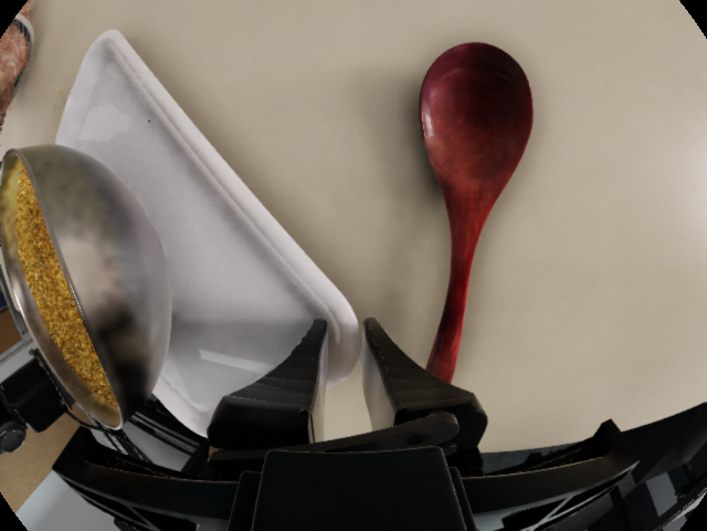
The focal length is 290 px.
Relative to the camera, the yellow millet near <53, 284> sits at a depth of four inches.
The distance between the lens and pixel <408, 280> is five inches.
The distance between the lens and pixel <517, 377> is five inches.
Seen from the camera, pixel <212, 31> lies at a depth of four inches.
